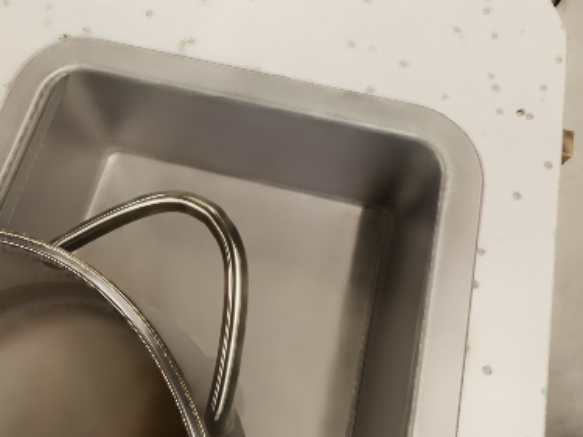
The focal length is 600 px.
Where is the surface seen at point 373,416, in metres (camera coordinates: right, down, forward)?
(0.030, 0.071, 0.239)

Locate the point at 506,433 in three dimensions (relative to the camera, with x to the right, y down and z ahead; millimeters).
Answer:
(66, 64, 202)

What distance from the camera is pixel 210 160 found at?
0.281 m

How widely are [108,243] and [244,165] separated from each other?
7.4 centimetres

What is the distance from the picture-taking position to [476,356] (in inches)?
8.17

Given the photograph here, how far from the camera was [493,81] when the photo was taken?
0.769ft

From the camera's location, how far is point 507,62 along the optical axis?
0.777 ft

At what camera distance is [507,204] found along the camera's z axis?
0.727ft

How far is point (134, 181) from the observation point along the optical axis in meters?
0.289

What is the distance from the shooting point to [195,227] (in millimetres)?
284

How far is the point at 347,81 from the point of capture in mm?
233

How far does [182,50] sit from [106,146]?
0.076m

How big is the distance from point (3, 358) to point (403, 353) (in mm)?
131

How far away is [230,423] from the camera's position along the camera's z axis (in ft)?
0.426

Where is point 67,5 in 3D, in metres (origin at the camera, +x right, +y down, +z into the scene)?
(-0.096, -0.092, 0.239)
